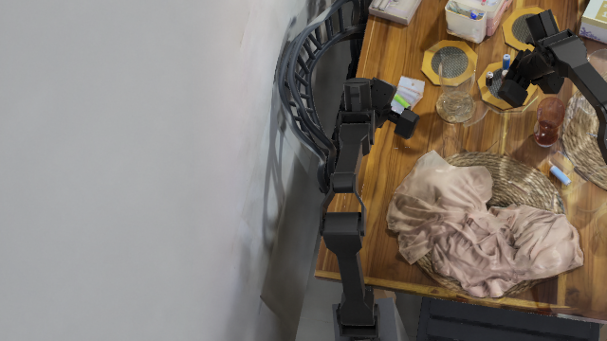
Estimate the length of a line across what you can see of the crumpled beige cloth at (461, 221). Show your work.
Physical span ≈ 40.8 cm
Opposite edges: (395, 189), (562, 271)
Apparent span = √((562 - 395)² + (271 - 189)²) = 186 px
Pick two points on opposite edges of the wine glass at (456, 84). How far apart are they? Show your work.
Physical span ≈ 7.5 cm
Opposite edges: (440, 84), (473, 84)
Apparent span = 473 - 440 = 33 px
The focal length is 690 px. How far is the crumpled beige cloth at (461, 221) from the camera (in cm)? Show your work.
Depth = focal length · physical span / apparent span = 690 · 40.8 / 186 = 151.4 cm
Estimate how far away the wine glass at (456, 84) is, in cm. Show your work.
Depth = focal length · physical span / apparent span = 690 · 7.5 / 33 = 156.8 cm
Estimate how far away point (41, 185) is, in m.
0.963
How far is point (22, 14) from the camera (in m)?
0.891
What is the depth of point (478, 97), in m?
1.738
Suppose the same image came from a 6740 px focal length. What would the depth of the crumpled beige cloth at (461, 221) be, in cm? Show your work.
Depth = focal length · physical span / apparent span = 6740 · 40.8 / 186 = 1478.5 cm
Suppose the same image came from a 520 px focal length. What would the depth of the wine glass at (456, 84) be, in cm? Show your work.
Depth = focal length · physical span / apparent span = 520 · 7.5 / 33 = 118.2 cm
